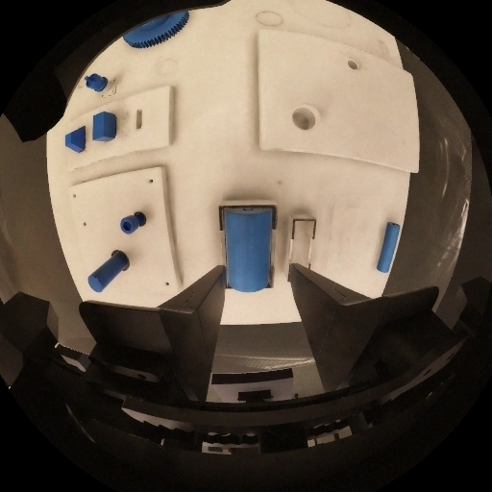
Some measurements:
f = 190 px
Prompt: what's the forward distance to the blue block at pixel (106, 126) from the fingertips along the tool axis
In cm, please.
Response: 2.6

Prompt: I need to point straight at the thin blue cylinder at pixel (387, 239). How much left/right, how much up/down (cm)? Positive means left and up.
Response: -12.8, +0.7

Prompt: What is the distance that the fingertips are from the small blue block at pixel (76, 138) (cm)?
Response: 18.3

Prompt: How far must the jaws travel forward to reach the level of the blue cylinder at pixel (107, 275) (cm)?
Response: 0.9

Prompt: does the gripper's pointing line pass within 5 cm of the blue cylinder at pixel (107, 275)
Response: nope

Prompt: How far away is the point at (292, 337) from the hand's fingertips (cm)?
Response: 14.8

